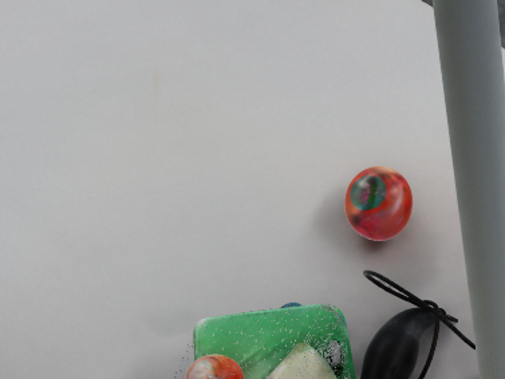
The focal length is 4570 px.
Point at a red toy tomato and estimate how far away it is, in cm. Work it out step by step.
Position in the image: (385, 197)
Edge pixels: (378, 166), (378, 240)
Size in the image = 240 - 166 = 74 px
True size ≈ 6.2 cm
Depth = focal length * true size / size in the image = 4570 * 6.2 / 74 = 382.9 cm
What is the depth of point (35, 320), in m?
3.81
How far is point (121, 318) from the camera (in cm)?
380.8
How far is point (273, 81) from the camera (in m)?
3.88
